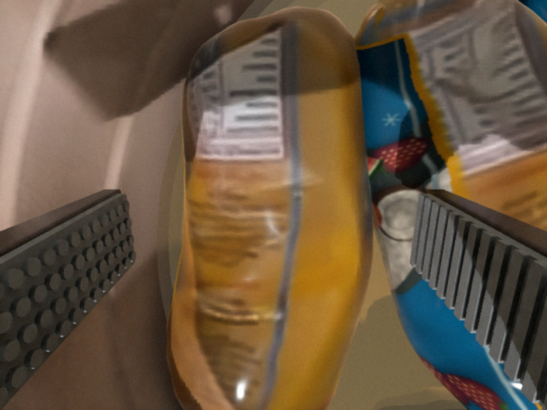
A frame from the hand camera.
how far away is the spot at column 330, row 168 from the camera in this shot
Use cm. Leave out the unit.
12

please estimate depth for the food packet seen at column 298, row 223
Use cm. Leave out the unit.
13

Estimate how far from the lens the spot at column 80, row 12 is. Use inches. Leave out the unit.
4

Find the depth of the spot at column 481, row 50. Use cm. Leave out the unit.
11

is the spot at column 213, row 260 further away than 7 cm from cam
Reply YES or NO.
YES.

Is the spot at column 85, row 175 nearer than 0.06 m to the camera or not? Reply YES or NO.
NO.

